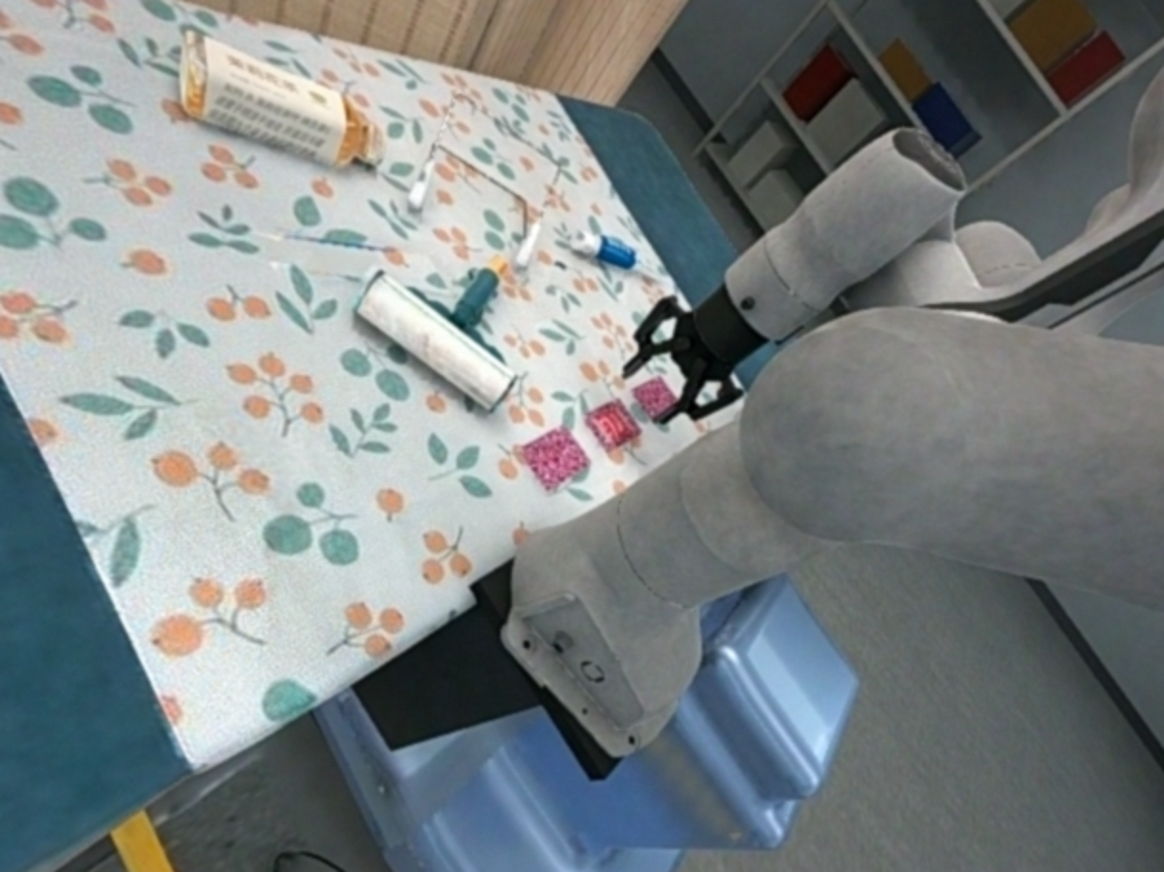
Of the amber drink bottle at column 297, row 123 and the bent metal wires at column 528, row 247, the one with the larger depth is the bent metal wires.
For the amber drink bottle at column 297, row 123, the width is 0.071 metres.
